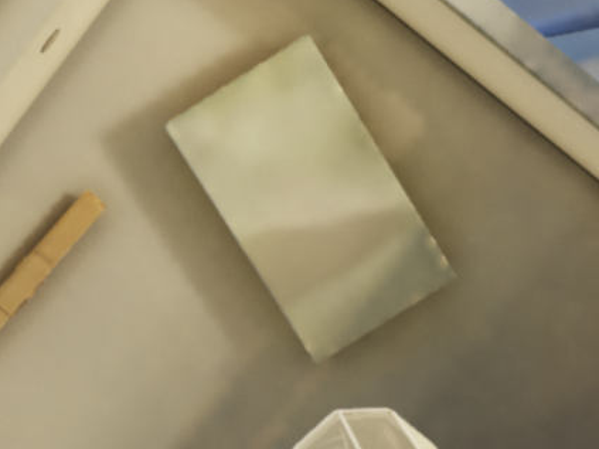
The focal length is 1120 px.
depth of the small box near column 336, row 224 (cm): 37.5
the small box near column 336, row 224 / the point at column 307, row 384 distance (cm): 7.0
camera range to the point at column 164, row 167 (cm): 40.1
the point at column 167, row 179 distance from lens (cm): 40.1
the point at column 307, row 384 distance from viewpoint (cm): 41.2
distance camera to the point at column 438, row 13 (cm): 35.1
distance the point at column 167, row 179 to the point at column 449, row 223 (cm): 10.3
depth of the point at column 429, row 65 (cm): 40.4
